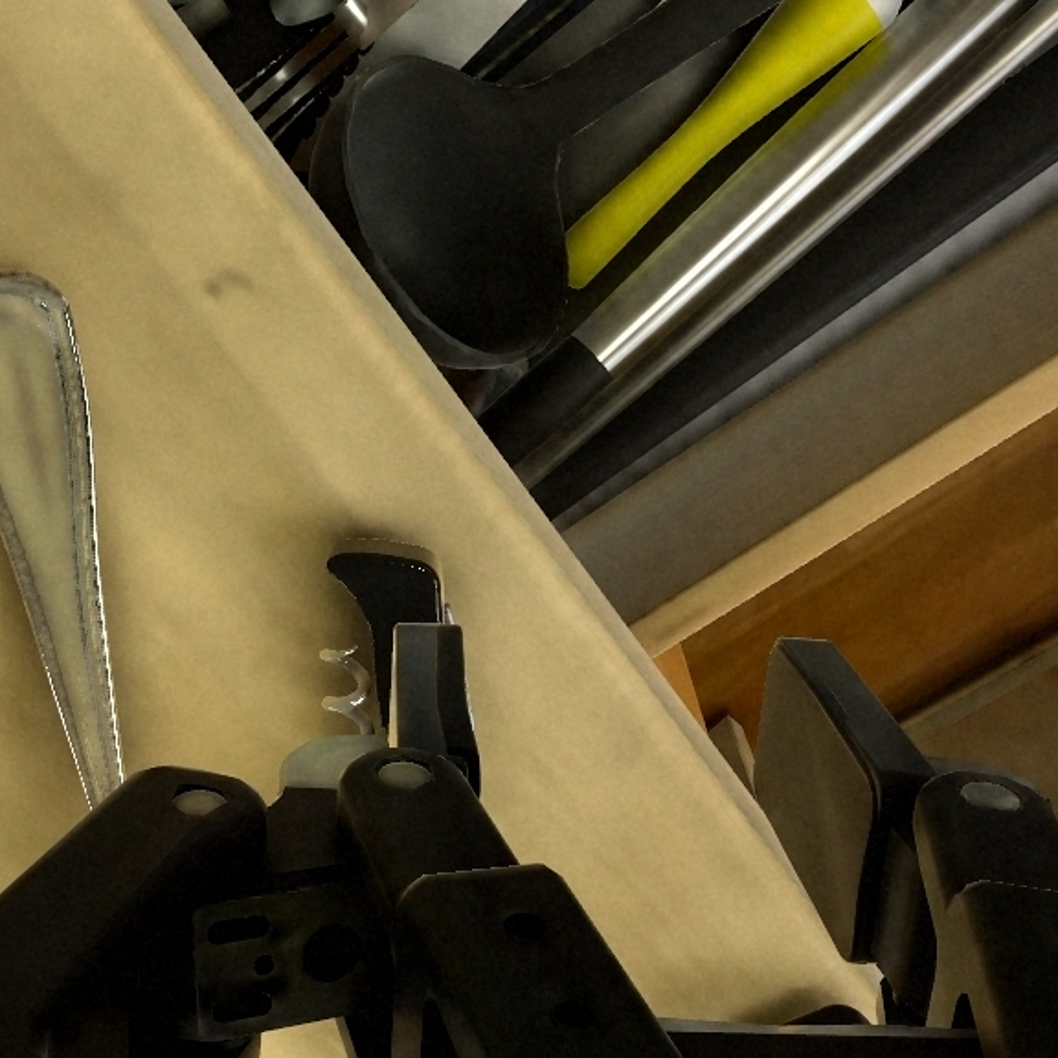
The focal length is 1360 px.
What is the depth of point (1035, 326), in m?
0.328
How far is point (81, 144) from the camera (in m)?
0.218
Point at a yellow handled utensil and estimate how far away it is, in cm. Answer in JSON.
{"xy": [754, 83], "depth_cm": 35.6}
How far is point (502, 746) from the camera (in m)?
0.246
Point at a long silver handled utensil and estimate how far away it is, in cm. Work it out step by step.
Location: (796, 179)
Opposite edges: (724, 181), (776, 238)
Apparent size = sqrt((776 - 724)^2 + (238 - 181)^2) = 77 px
Actual size ≈ 2.0 cm
Depth = focal length * actual size / apparent size = 1360 * 2.0 / 77 = 35.3 cm
